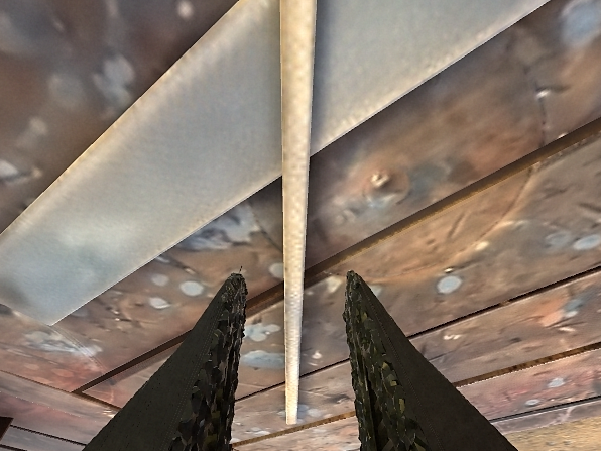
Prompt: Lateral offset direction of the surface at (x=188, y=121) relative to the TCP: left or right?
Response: Easy: left.

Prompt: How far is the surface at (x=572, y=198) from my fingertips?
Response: 10.3 cm in a straight line.

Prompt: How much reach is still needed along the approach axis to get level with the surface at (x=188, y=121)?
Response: The surface at (x=188, y=121): 1.5 cm.

